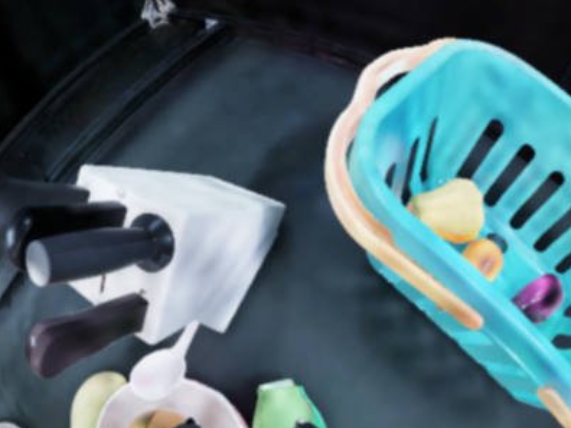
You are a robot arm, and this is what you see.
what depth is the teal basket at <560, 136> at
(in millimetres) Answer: ~165 mm
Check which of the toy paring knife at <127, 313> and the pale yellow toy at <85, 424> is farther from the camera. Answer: The pale yellow toy
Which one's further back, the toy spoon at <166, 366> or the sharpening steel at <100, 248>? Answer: The toy spoon
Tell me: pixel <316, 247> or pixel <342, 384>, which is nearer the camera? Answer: Pixel <342, 384>
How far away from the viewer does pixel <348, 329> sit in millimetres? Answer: ~218 mm
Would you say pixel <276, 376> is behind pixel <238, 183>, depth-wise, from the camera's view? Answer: No
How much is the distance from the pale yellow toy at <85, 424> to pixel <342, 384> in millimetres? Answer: ~190 mm
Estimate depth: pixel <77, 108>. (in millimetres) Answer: ~365 mm
